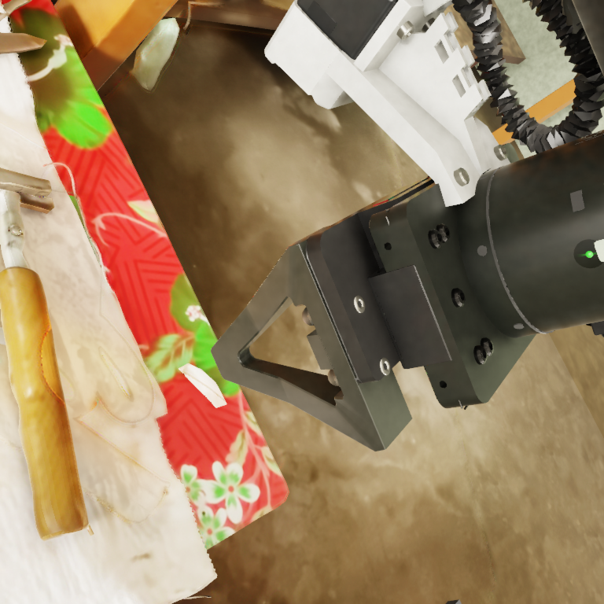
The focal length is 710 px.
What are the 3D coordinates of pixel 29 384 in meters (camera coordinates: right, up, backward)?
(-0.147, -0.045, -0.380)

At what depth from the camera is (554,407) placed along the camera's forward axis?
151.4cm

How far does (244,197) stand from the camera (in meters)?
1.115

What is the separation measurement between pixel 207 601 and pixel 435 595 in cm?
40.1

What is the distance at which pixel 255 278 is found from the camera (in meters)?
1.055

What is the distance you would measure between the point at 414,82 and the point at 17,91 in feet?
1.133

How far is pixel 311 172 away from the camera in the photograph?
4.148 ft

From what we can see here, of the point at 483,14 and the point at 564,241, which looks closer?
the point at 564,241

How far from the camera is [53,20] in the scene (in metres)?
0.535

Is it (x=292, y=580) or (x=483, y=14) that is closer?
(x=483, y=14)

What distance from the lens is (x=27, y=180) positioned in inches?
17.20

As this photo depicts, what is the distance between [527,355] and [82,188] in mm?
1238

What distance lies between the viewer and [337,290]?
0.201 metres

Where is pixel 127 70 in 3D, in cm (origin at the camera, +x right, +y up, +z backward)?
(-26.0, 34.5, -105.4)

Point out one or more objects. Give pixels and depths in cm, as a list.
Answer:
- paper offcut [211,390]: 48.9 cm
- hammer [64,510]: 36.3 cm

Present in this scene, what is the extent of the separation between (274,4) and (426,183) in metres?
0.961

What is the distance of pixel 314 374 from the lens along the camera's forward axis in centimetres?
24.5

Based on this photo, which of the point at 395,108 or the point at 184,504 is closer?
the point at 395,108
